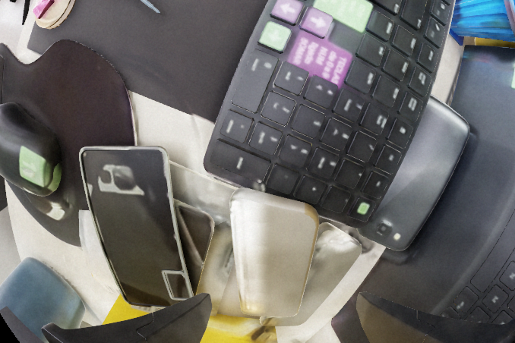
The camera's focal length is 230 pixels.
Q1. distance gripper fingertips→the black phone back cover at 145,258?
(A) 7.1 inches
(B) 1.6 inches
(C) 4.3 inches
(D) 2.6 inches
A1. C

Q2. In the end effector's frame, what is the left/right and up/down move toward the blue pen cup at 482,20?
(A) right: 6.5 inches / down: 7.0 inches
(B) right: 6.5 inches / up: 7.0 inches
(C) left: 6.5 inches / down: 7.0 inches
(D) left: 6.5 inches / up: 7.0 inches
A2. B

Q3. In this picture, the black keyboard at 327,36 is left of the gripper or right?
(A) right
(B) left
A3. A

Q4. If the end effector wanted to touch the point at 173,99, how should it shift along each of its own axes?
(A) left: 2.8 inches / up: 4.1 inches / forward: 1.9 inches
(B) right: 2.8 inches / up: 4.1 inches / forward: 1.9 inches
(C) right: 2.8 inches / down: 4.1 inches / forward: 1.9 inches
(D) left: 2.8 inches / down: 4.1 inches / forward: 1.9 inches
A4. A

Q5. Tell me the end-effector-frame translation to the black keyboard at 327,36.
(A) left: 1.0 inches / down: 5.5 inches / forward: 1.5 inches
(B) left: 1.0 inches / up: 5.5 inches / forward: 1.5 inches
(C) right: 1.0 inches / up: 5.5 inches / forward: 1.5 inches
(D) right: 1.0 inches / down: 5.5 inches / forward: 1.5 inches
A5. C

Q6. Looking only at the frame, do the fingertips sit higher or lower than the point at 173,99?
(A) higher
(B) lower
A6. B

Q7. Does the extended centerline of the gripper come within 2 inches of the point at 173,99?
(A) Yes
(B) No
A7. B

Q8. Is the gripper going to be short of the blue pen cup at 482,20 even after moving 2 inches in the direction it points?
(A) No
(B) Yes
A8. A

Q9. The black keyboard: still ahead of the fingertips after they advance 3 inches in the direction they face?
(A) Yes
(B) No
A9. B

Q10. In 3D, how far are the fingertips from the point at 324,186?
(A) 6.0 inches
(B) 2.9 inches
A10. B

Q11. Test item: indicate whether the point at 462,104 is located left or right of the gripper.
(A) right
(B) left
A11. A

